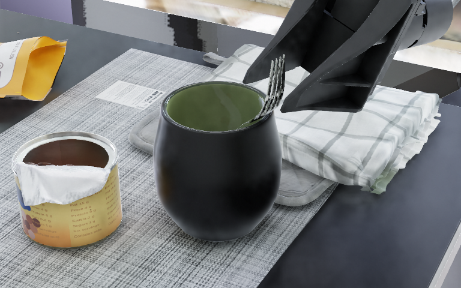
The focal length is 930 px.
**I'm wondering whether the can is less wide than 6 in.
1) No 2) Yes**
2) Yes

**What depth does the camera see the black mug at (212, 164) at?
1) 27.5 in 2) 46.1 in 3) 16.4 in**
1) 27.5 in

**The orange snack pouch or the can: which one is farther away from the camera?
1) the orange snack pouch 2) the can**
1) the orange snack pouch

